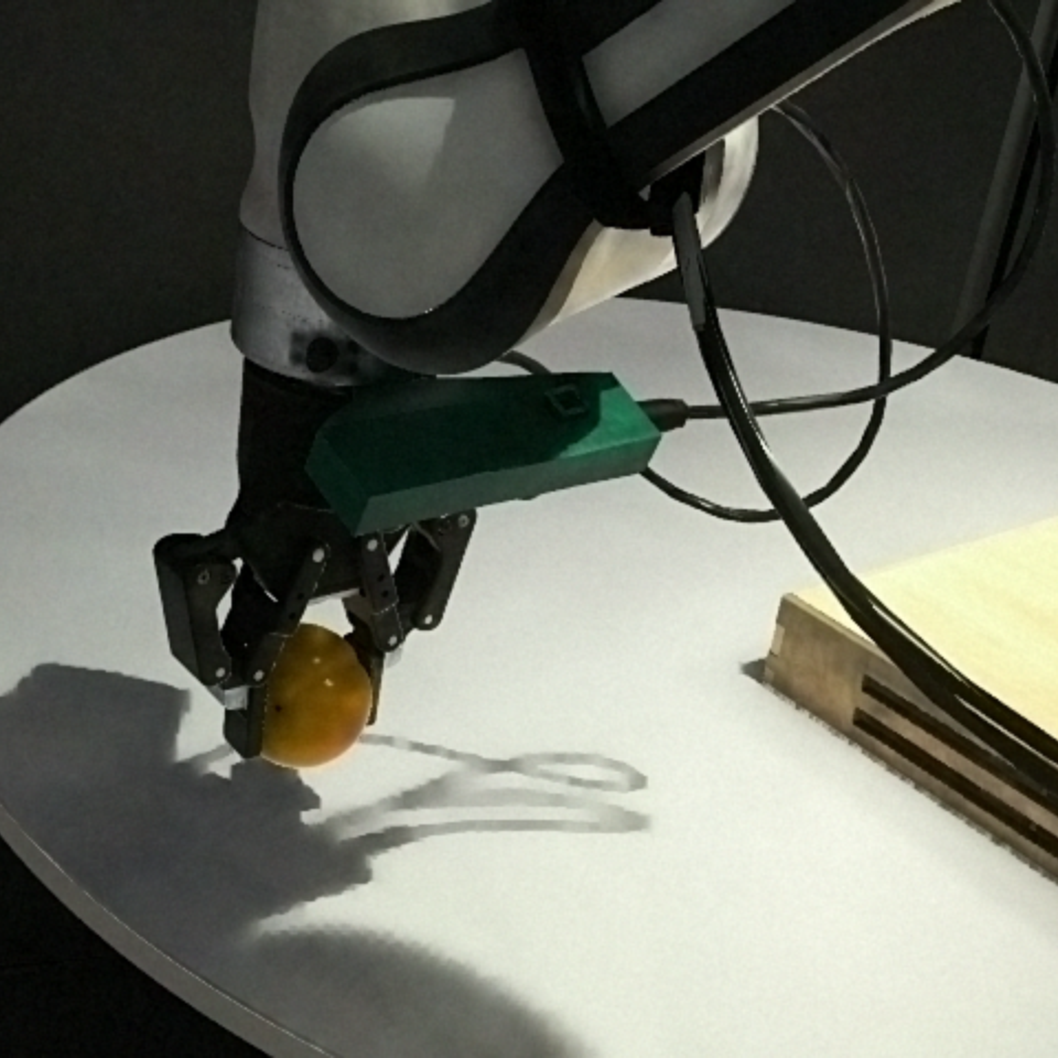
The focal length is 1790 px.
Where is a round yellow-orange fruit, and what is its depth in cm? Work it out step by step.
Location: (331, 675)
Edges: (312, 766), (325, 628)
Size in pixels = √((325 − 312)² + (766 − 628)²) = 139 px
Real size ≈ 5.8 cm
Depth = focal length × real size ÷ size in pixels = 1790 × 5.8 ÷ 139 = 74.7 cm
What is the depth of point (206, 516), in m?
1.076
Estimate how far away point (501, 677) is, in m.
0.944
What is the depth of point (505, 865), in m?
0.800
